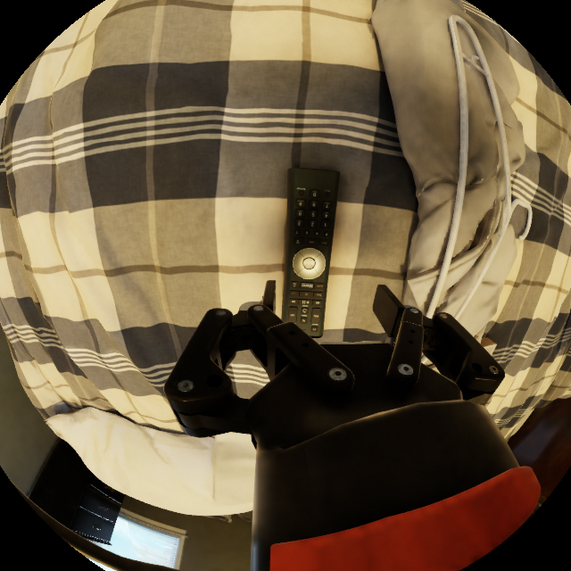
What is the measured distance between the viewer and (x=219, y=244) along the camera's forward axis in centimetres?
23.2

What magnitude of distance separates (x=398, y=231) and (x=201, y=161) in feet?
0.712

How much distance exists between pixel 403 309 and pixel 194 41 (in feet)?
1.004

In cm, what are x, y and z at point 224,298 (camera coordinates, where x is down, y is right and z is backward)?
(1.5, -7.1, -26.3)

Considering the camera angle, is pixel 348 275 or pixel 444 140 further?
pixel 348 275

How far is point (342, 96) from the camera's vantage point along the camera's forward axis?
0.176 m

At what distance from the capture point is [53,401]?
1.032 feet

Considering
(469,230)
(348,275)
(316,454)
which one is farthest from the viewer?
(348,275)

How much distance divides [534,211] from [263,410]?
467 millimetres

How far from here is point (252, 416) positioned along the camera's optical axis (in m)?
0.063

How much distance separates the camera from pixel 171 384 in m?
0.066

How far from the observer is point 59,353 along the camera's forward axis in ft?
0.898

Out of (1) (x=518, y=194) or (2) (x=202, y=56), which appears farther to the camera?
(1) (x=518, y=194)

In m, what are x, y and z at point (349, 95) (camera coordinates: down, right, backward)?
(-0.191, 0.064, -0.174)

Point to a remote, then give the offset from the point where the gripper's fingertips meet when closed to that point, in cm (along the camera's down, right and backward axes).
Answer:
[310, 232], offset (-5.4, -0.5, -5.1)

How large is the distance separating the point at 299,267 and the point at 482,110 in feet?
0.847

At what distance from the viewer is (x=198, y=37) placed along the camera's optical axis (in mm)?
126

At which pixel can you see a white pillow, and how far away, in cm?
[171,457], 35.0 cm

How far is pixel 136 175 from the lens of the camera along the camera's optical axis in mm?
192
